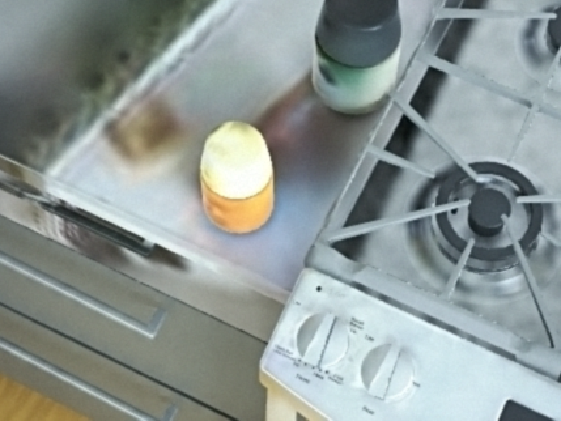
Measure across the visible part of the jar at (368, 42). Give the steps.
Physical size ≈ 8.8 cm
Edges: (315, 39), (401, 45)
Size in pixels = √((401 − 315)² + (45 − 39)²) = 86 px
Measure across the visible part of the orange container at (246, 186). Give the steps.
Physical size ≈ 7.2 cm
Edges: (200, 177), (272, 177)
Size in pixels = 272 − 200 = 72 px
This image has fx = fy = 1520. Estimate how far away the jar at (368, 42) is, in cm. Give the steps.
Depth = focal length × physical size / size in pixels = 1520 × 8.8 / 86 = 155.5 cm
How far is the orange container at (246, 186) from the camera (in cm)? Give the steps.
Depth = focal length × physical size / size in pixels = 1520 × 7.2 / 72 = 152.0 cm
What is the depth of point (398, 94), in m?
1.604
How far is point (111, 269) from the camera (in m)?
1.755
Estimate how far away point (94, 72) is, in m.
1.642
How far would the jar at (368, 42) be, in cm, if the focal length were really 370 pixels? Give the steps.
Depth = focal length × physical size / size in pixels = 370 × 8.8 / 86 = 37.9 cm
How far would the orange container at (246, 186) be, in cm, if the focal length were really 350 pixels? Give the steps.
Depth = focal length × physical size / size in pixels = 350 × 7.2 / 72 = 35.0 cm
